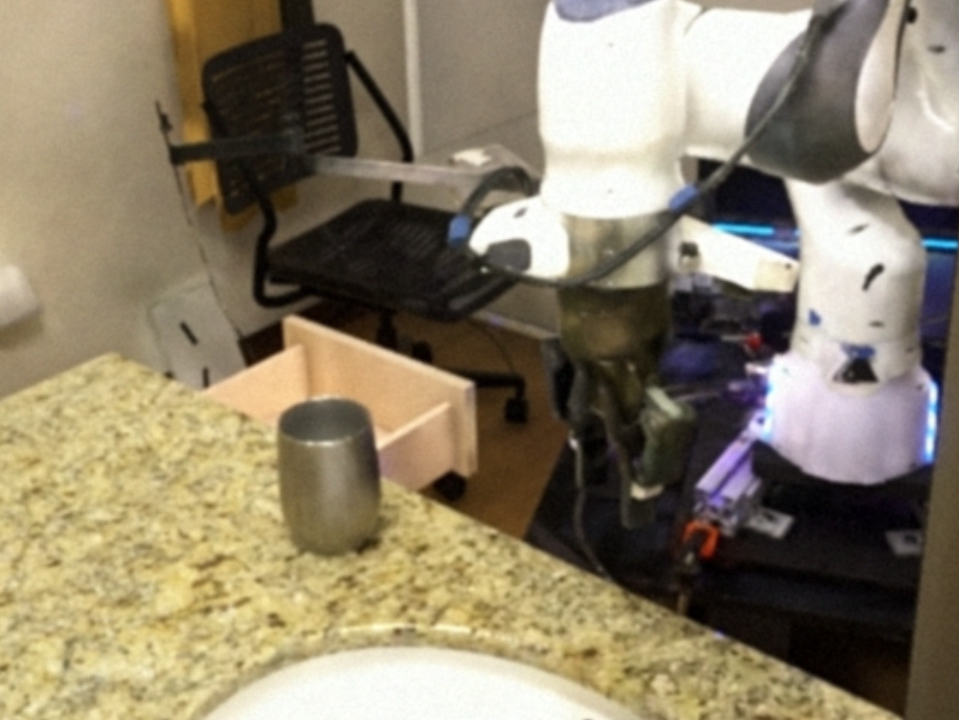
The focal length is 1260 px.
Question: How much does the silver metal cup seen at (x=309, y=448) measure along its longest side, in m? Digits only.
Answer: 0.13

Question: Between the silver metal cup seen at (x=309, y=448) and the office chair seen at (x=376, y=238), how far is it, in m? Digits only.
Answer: 1.76

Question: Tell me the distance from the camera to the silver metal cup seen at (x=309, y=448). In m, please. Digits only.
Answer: 1.01

